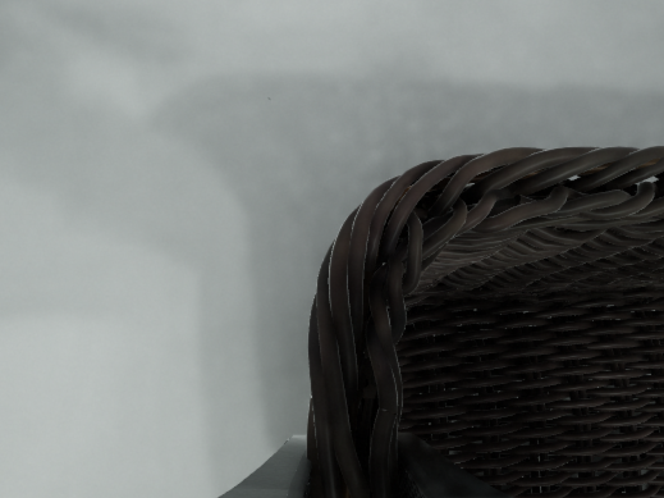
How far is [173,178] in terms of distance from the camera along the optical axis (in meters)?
0.183

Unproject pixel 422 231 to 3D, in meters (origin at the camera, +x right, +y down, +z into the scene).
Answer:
(0.017, -0.003, 0.091)

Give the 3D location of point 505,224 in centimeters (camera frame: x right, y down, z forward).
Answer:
(3.2, -0.5, 9.3)

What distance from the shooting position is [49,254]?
0.171 meters

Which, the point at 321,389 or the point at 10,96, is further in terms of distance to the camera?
the point at 10,96

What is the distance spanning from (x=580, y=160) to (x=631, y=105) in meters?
0.179

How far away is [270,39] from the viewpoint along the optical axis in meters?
0.197

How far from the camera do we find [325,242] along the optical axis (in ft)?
0.643

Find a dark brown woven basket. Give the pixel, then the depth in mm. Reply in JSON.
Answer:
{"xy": [616, 260], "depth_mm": 154}

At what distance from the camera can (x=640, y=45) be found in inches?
9.66

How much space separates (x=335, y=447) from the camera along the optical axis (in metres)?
0.085

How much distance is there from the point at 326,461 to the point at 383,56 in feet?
0.563

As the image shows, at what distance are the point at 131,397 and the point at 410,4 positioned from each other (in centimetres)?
19.1

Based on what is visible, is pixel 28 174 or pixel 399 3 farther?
pixel 399 3

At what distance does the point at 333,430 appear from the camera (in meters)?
0.085

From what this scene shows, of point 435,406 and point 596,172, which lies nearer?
point 596,172

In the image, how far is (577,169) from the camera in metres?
0.098

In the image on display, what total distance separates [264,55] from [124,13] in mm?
52
